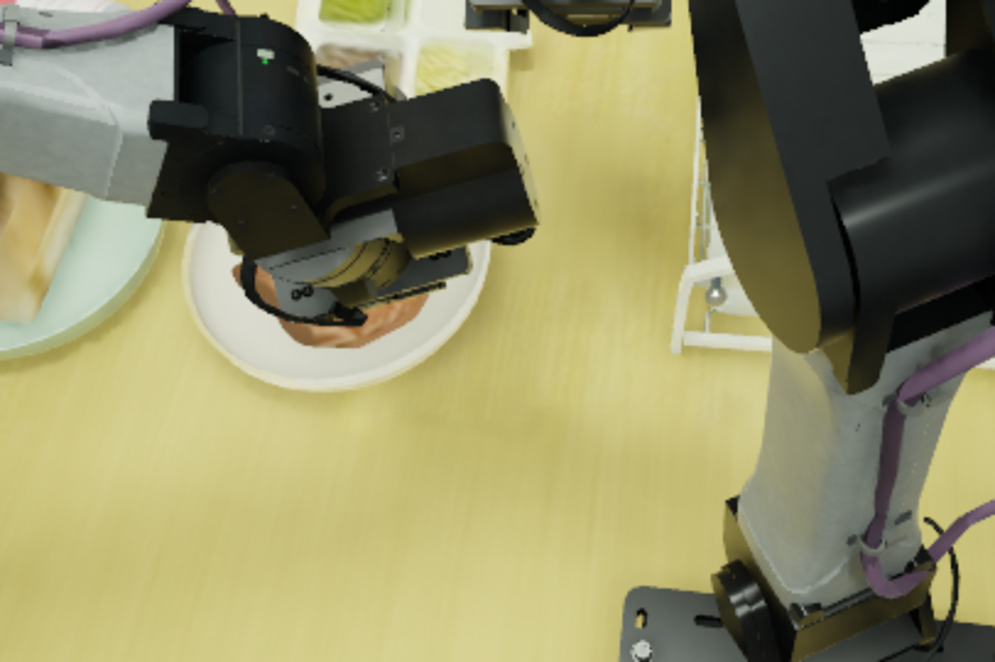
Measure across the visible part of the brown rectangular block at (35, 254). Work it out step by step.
Real size ≈ 4.2 cm
Edges: (0, 239), (58, 264)
Size in the image = √((58 - 0)² + (264 - 239)²) = 63 px
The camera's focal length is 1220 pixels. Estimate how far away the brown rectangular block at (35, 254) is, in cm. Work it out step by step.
Distance from the camera = focal length · real size / size in the image = 1220 · 4.2 / 63 = 81.3 cm
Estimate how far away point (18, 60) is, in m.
0.432
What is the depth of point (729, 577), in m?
0.531
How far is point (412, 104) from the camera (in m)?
0.521
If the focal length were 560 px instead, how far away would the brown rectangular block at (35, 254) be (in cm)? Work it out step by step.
Distance from the camera = focal length · real size / size in the image = 560 · 4.2 / 63 = 37.3 cm
